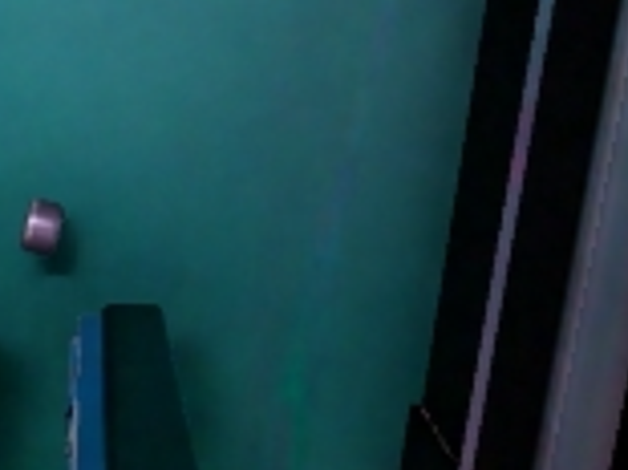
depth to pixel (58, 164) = 4.0 in
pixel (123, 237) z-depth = 4.1 in
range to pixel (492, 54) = 4.0 in
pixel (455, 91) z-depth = 4.2 in
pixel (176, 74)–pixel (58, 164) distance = 0.6 in
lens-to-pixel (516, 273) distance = 3.3 in
